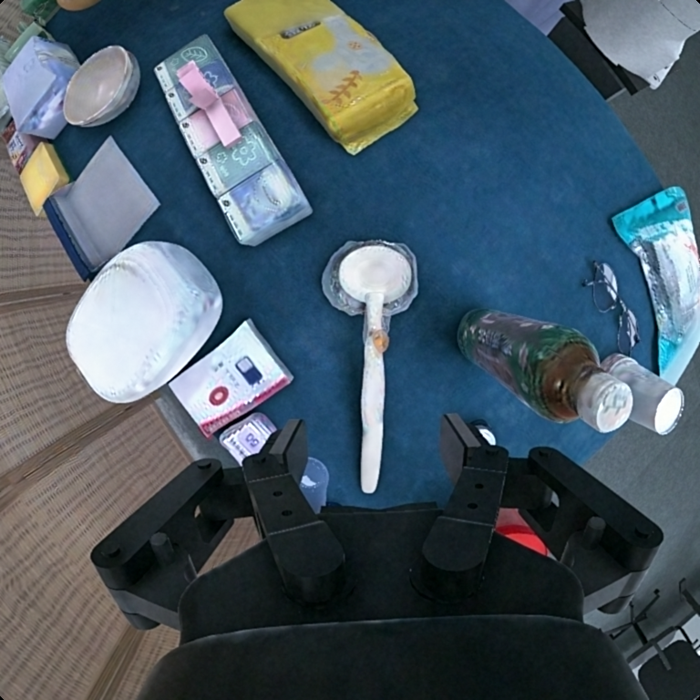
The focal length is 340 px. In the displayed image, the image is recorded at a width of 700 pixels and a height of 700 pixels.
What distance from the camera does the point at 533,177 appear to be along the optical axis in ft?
1.033

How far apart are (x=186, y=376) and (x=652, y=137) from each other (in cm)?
191.7

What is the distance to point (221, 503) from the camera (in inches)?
3.92

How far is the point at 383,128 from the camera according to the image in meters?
0.309

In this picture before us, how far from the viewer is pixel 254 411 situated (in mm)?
387

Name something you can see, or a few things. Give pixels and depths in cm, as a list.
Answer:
- white rounded container (159, 311): 24.0 cm
- yellow sponge (38, 176): 30.0 cm
- yellow package (336, 67): 25.6 cm
- bottle (553, 374): 17.2 cm

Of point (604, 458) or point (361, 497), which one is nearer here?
point (361, 497)

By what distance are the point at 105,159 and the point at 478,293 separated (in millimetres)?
509

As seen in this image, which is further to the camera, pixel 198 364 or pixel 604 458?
pixel 604 458

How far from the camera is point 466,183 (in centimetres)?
32.2

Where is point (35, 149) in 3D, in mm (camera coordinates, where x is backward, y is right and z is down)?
(-298, -493, -313)

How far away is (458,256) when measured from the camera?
13.40 inches

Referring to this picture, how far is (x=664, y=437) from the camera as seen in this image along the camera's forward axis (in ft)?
3.835

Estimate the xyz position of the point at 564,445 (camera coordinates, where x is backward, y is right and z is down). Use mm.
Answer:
(-382, 290, 129)

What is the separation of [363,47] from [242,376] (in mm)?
379

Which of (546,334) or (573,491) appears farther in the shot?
(546,334)

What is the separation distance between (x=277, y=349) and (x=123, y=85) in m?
0.384

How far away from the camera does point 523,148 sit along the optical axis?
308 millimetres
